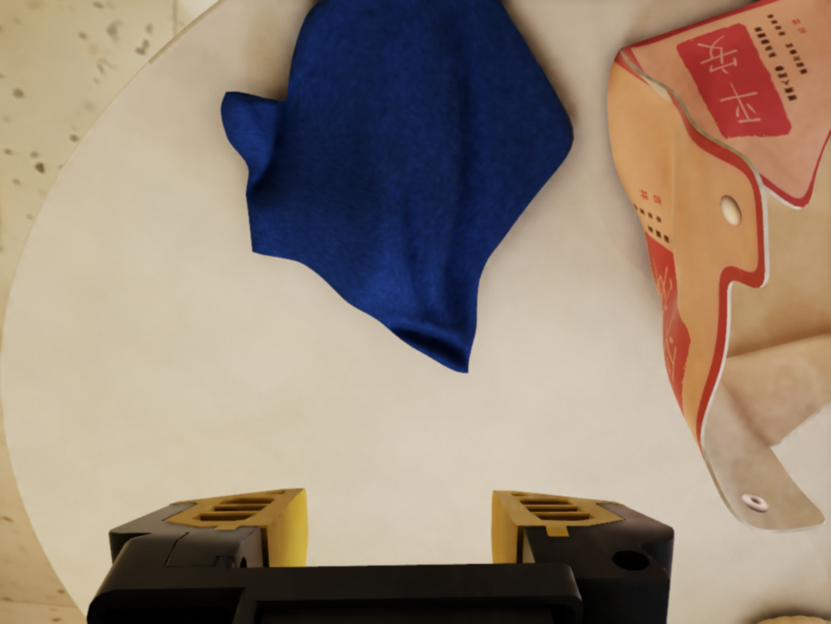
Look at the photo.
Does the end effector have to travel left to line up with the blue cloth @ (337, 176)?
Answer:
yep
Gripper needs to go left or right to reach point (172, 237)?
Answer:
left
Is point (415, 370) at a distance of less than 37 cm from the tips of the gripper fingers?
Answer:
yep
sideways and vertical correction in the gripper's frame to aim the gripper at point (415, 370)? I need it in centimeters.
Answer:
right by 0.4 cm and down by 5.4 cm
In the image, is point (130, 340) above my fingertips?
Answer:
yep
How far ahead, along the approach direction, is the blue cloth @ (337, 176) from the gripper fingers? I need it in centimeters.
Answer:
roughly 19.5 cm
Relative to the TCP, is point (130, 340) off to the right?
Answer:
nope
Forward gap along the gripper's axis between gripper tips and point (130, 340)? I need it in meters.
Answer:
roughly 0.264 m
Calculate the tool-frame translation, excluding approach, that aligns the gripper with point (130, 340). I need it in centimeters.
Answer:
left by 15.3 cm and down by 3.4 cm
